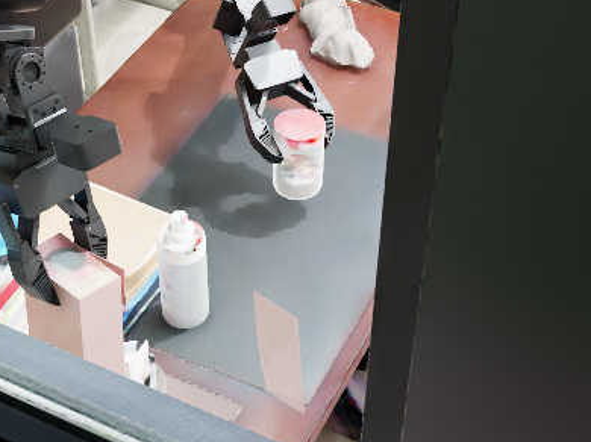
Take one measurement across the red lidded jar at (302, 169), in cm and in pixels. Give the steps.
Physical span ≈ 6.9 cm
Edges: (272, 169), (322, 169)
Span in pixels = 322 - 272 = 50 px
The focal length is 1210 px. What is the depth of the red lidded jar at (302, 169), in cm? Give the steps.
Distance from the camera = focal length * physical span / span in pixels = 1210 * 6.9 / 50 = 167.0 cm
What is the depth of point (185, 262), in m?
1.49
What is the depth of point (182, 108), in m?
1.91
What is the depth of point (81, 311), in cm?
117.7
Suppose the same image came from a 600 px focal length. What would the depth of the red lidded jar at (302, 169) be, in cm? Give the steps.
Distance from the camera = focal length * physical span / span in pixels = 600 * 6.9 / 50 = 82.8 cm
